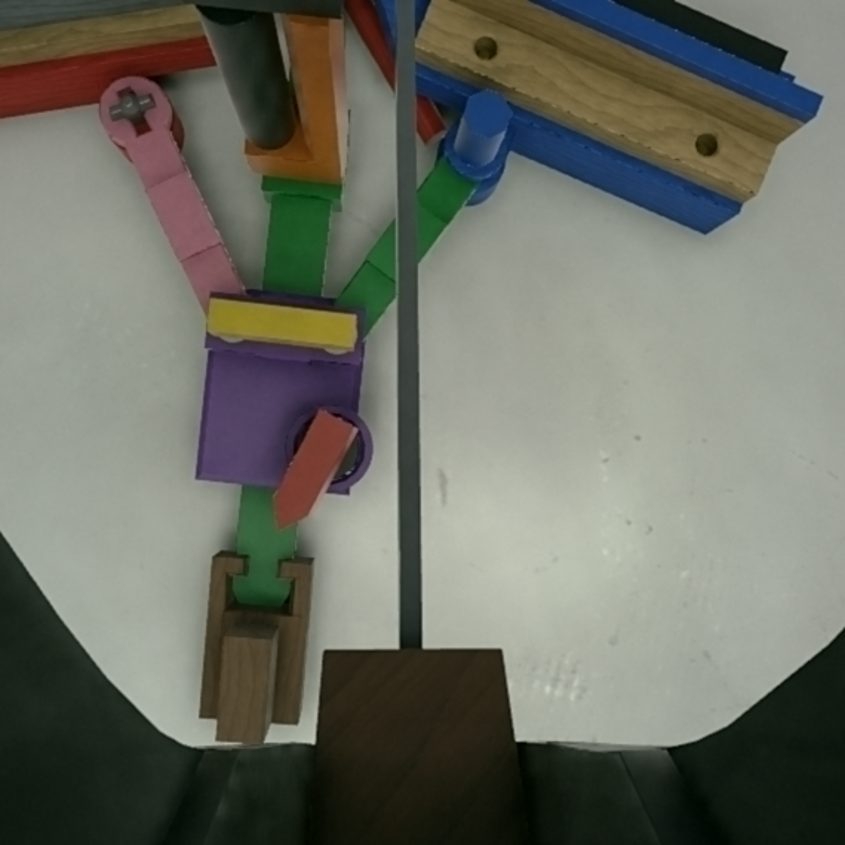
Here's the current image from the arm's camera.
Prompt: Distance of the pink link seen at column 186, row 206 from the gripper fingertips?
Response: 26.1cm

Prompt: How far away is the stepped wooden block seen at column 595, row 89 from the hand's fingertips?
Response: 27.4cm

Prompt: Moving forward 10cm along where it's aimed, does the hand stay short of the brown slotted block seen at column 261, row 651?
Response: Yes

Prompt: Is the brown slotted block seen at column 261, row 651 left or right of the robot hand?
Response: Left

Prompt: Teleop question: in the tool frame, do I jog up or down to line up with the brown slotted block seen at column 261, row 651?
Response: Down

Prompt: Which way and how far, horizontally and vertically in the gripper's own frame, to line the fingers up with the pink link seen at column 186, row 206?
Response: Left: 8.4cm, up: 3.3cm

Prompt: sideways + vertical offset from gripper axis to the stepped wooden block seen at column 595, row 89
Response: Right: 7.1cm, up: 7.4cm

